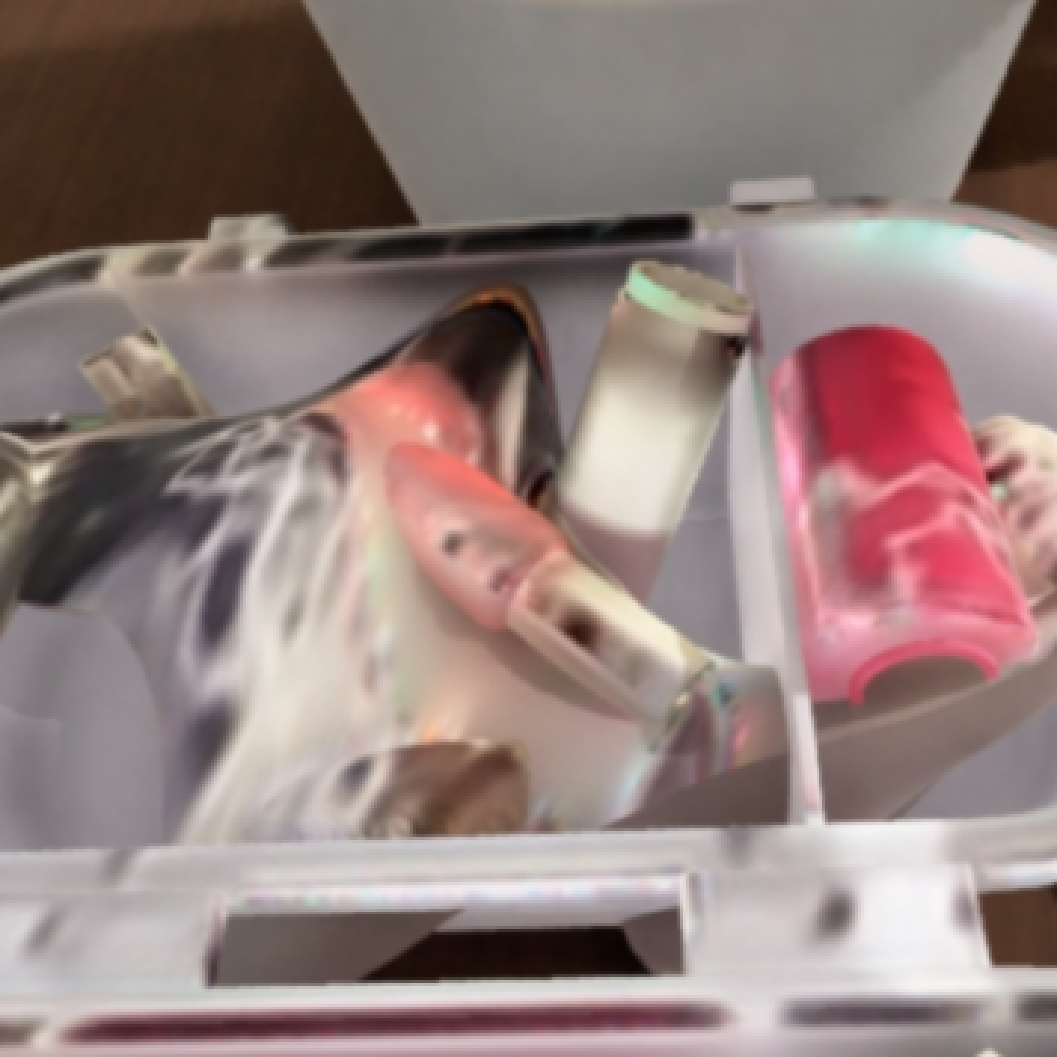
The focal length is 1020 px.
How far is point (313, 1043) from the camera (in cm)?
9.2
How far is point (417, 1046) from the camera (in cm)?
9.1
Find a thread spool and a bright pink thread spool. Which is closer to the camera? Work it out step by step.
Thread spool: pixel (619, 515), depth ≈ 14.1 cm
Bright pink thread spool: pixel (865, 455), depth ≈ 11.8 cm
Depths: 11.8 < 14.1
Closer to the camera: bright pink thread spool
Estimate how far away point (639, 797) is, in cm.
11.7
